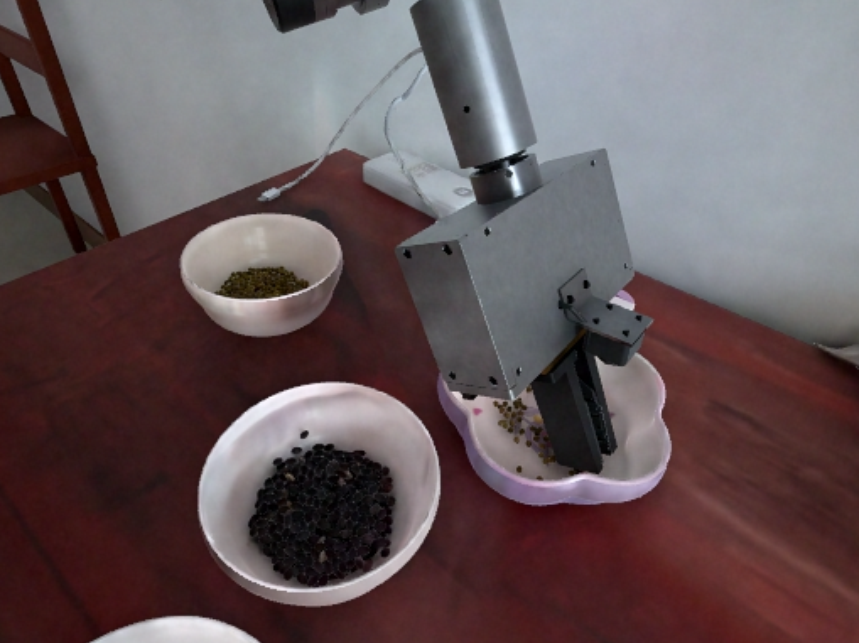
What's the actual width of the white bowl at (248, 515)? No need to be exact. The physical width of the white bowl at (248, 515) comes out to 5 inches.
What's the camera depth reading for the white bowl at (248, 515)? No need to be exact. The white bowl at (248, 515) sits 12 inches from the camera.
